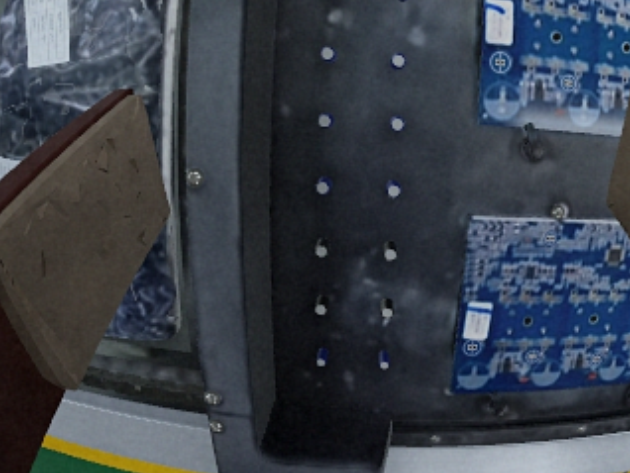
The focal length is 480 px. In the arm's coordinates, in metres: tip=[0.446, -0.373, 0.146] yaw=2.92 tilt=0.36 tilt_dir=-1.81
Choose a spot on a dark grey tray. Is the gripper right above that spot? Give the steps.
Dark grey tray: at (343, 426)
Going straight down, the gripper lands at: (380, 118)
Offset right in the picture ≈ -0.021 m
Offset up in the picture ≈ -0.147 m
Picture right, in the arm's axes = (cos(yaw), sin(yaw)) = (cos(2.92), sin(2.92)) = (-0.976, 0.220)
Picture up, in the arm's axes = (-sin(yaw), cos(yaw)) = (-0.220, -0.976)
Move = offset right * picture right + offset up * picture up = -0.021 * (-0.976, 0.220) + (-0.147) * (-0.220, -0.976) = (0.053, 0.139) m
Target = tip + move = (0.446, -0.373) + (0.053, 0.139) = (0.499, -0.234) m
Distance to move = sqrt(0.053^2 + 0.139^2) = 0.149 m
Lined up (within 0.02 m)? 0.149 >= 0.02, so no
